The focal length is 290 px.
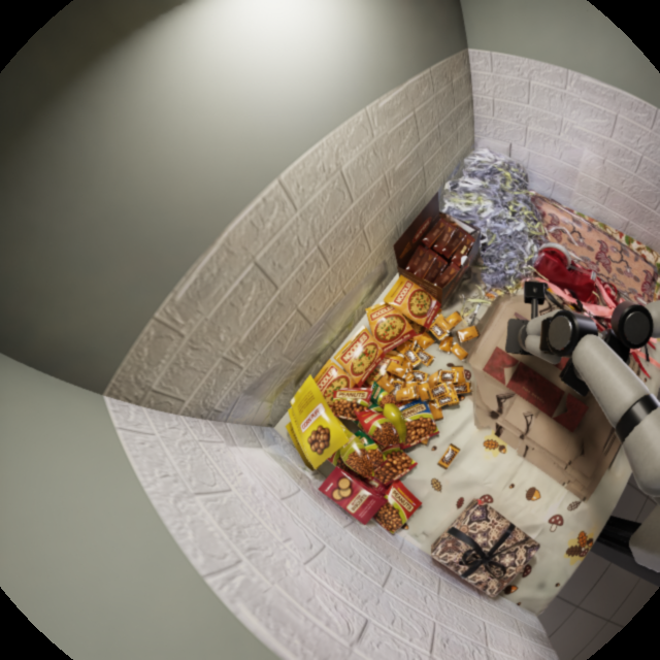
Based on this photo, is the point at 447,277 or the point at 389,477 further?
the point at 447,277

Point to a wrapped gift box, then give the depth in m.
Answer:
(468, 550), 0.382 m

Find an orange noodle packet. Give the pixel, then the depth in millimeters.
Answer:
(421, 304), 652 millimeters

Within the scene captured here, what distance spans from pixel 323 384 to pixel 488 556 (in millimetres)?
516

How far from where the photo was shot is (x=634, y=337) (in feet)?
0.784

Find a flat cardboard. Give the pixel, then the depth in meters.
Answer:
[592, 434], 0.433 meters

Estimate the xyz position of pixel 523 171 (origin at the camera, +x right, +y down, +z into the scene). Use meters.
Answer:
(0.624, -0.511, 0.685)

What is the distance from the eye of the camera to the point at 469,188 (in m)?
0.681

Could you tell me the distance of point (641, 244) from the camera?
1.635ft

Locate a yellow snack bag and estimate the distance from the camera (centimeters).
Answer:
(312,414), 57.0 centimeters

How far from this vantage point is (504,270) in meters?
0.655

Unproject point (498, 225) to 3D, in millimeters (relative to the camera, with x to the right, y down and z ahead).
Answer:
(432, -268, 618)

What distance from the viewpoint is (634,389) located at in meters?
0.176

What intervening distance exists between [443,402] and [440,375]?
64mm

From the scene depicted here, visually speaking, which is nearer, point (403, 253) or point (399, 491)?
point (399, 491)

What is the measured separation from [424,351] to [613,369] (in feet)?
1.533

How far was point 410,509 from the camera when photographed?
1.691ft

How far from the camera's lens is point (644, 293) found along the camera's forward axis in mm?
477

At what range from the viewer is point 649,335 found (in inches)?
8.79

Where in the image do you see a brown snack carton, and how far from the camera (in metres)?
[411, 235], 0.651 metres

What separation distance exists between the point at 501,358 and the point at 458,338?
0.385 feet

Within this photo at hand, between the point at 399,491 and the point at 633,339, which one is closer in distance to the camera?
the point at 633,339
